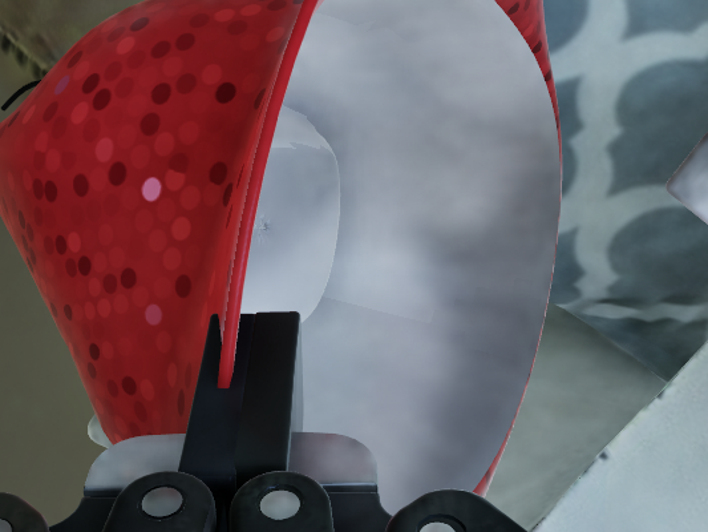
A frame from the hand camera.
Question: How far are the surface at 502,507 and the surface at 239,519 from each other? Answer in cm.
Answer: approx. 65.0 centimeters

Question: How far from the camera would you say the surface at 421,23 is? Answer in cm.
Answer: approx. 29.7 centimeters

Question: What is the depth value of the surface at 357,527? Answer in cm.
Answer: approx. 11.7 centimeters

